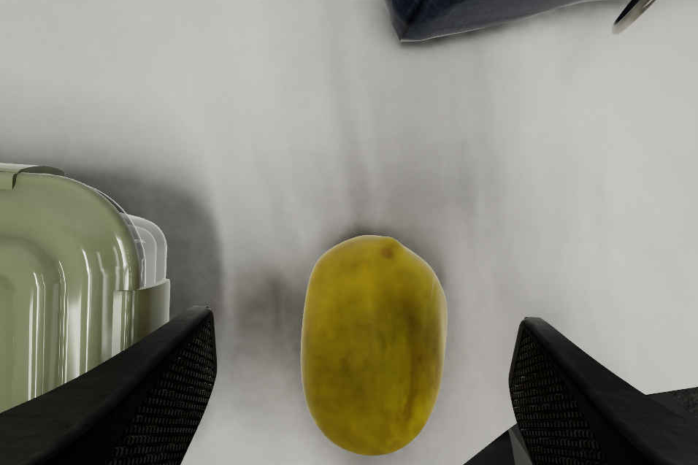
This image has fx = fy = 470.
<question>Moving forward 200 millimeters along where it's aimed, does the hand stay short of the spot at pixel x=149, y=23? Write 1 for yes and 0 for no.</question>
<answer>0</answer>
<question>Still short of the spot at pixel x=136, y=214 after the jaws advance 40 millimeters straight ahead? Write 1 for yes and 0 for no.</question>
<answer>1</answer>
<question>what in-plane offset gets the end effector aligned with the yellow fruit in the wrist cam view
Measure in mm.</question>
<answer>5 right, then 8 up</answer>
